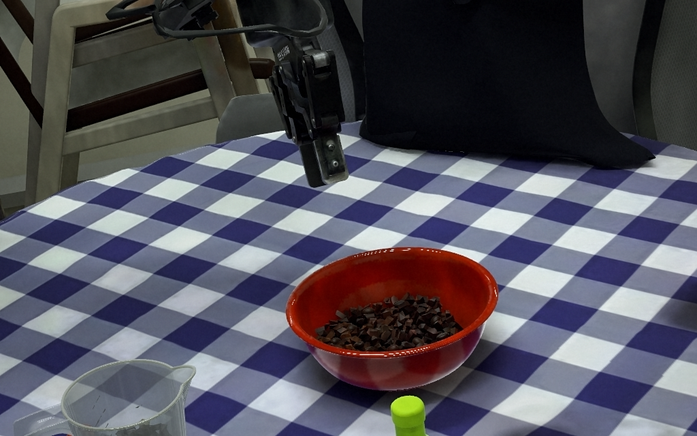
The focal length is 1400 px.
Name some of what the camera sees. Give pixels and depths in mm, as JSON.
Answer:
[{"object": "green bottle", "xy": [412, 409], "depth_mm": 830}]

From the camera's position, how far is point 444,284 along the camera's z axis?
1133mm

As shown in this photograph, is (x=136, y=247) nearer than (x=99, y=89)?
Yes

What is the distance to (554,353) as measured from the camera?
1084 millimetres

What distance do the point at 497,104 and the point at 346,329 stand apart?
36.9 cm

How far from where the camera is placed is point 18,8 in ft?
8.409

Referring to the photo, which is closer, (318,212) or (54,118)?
(318,212)

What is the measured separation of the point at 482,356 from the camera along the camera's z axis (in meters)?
1.092

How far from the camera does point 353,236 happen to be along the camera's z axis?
1.299m

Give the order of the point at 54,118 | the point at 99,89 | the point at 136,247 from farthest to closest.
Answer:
the point at 99,89 → the point at 54,118 → the point at 136,247

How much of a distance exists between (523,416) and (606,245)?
0.864 ft

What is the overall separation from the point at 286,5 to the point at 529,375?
34.8 cm

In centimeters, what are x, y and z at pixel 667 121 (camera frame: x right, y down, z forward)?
(36.6, -11.1, 160.3)

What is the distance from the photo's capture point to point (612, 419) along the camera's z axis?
3.279 ft

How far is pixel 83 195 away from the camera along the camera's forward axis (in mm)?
1448

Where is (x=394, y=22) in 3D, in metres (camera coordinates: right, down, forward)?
(0.047, -0.198, 1.414)

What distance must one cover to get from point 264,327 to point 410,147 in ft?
1.144

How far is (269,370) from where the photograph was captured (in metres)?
1.109
